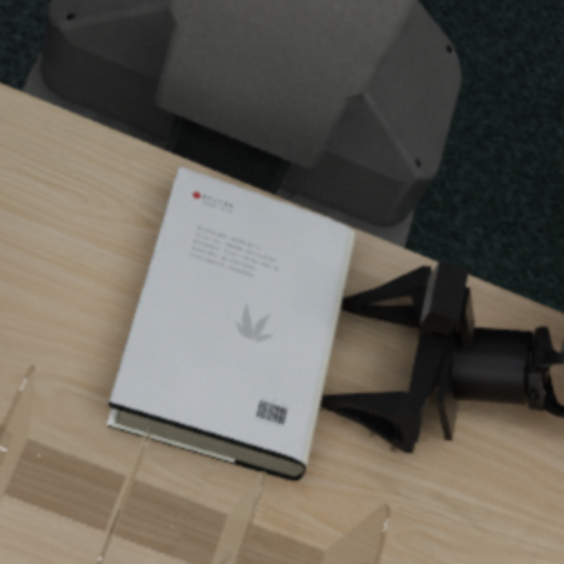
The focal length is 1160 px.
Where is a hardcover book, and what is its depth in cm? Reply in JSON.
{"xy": [208, 368], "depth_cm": 84.2}
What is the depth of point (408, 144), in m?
1.341
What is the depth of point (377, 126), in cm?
131.5
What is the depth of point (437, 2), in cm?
196.5
